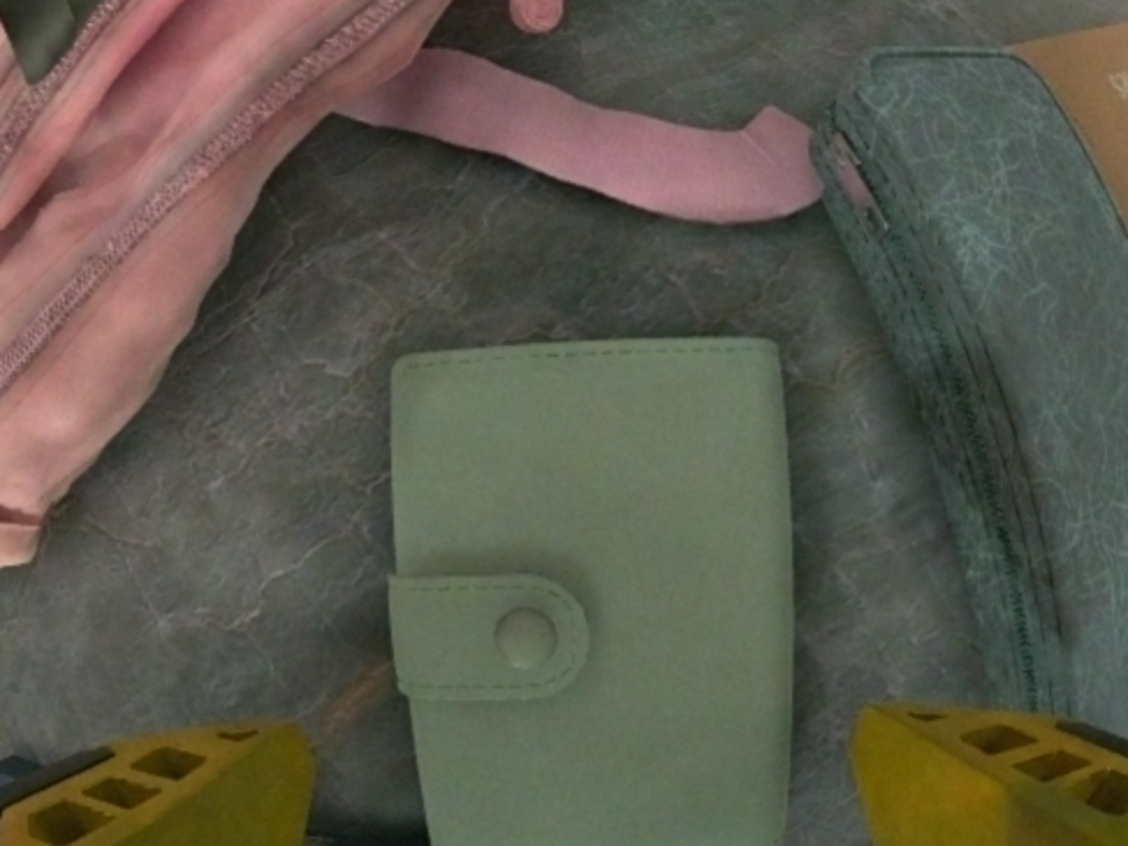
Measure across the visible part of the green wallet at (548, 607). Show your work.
True span ≈ 7.3 cm
Edge pixels: (389, 615), (791, 597)
Span in pixels = sqrt((791 - 389)^2 + (615 - 597)^2) = 402 px
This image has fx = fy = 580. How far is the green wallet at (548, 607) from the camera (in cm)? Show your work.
Distance = focal length * true span / span in pixels = 580 * 7.3 / 402 = 10.5 cm
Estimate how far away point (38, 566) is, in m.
0.111
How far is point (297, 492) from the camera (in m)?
0.113
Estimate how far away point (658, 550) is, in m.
0.100
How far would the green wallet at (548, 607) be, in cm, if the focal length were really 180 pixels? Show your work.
Distance = focal length * true span / span in pixels = 180 * 7.3 / 402 = 3.3 cm
